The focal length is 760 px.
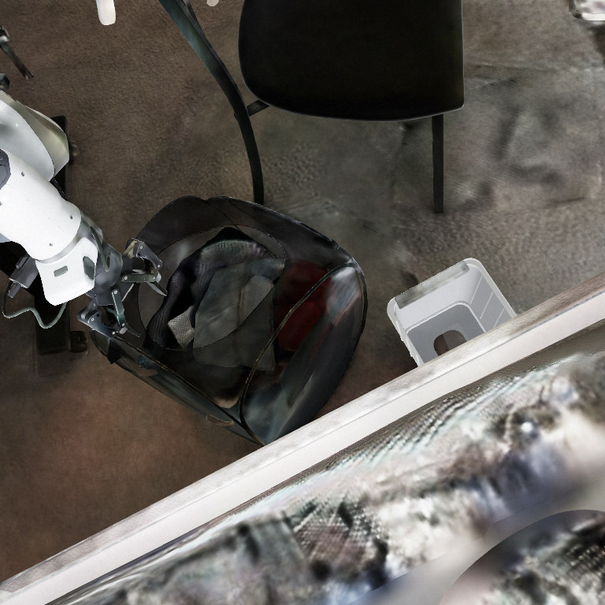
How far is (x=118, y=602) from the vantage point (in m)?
0.86

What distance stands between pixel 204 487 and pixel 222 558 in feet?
0.30

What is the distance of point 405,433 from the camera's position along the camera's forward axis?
91.1cm

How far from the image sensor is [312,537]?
0.88 metres

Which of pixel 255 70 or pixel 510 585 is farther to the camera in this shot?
pixel 255 70

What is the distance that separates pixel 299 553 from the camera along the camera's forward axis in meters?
0.87

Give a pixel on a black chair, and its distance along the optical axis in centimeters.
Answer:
[335, 70], 152.5 centimeters

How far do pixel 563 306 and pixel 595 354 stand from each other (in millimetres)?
83

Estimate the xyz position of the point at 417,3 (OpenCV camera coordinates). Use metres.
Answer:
(0.234, -0.612, 1.558)

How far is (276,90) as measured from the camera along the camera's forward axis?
1532 millimetres

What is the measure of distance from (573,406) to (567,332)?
0.14 metres

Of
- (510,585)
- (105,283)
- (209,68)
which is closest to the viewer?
(510,585)

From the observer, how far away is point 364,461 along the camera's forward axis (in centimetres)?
90.7

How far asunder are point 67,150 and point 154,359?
0.36 meters

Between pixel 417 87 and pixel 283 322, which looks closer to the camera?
pixel 283 322

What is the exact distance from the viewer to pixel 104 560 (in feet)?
3.08

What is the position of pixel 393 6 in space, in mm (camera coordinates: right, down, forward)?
(187, -607, 1562)

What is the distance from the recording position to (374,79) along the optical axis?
150.7cm
